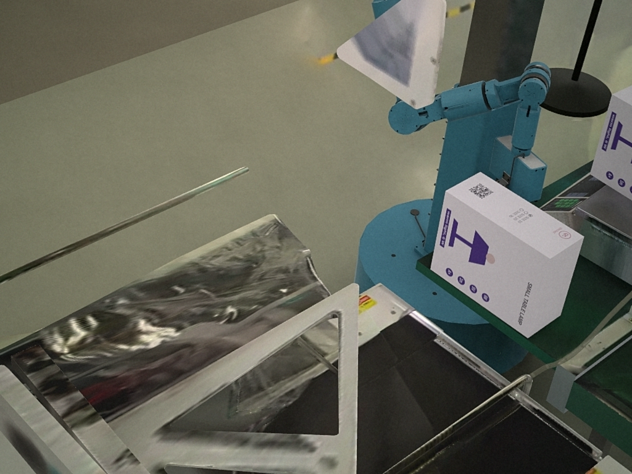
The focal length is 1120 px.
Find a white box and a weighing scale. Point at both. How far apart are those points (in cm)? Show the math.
White box: at (502, 247), depth ≈ 224.4 cm
Weighing scale: at (604, 213), depth ≈ 245.7 cm
Gap in the image plane ≈ 27.0 cm
Depth gap = 245.7 - 224.4 = 21.3 cm
Distance = √(gap in the image plane² + depth gap²) = √(27.0² + 21.3²) = 34.4 cm
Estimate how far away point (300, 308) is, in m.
2.018
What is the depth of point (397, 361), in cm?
213.8
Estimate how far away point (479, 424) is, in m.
2.036
